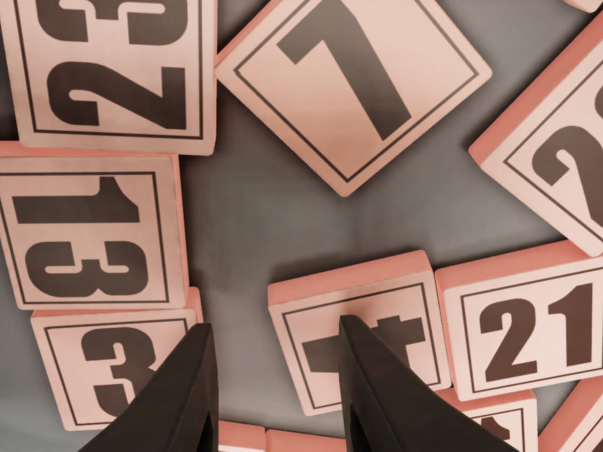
The camera sees the number tile near (393, 82) at a depth of 0.10 metres.
Between pixel (270, 246) and pixel (92, 35), the one lying at greater depth is pixel (270, 246).
The estimated depth of pixel (250, 22) from the camera is 0.10 metres.
The distance between the lens and pixel (139, 98) is 0.10 metres.
Between the number tile near (393, 82) and pixel (250, 22), the distance is 0.02 metres.
The scene depth at pixel (16, 268) is 0.11 metres.
Along the camera's viewing axis, pixel (331, 263) is 0.12 metres out.
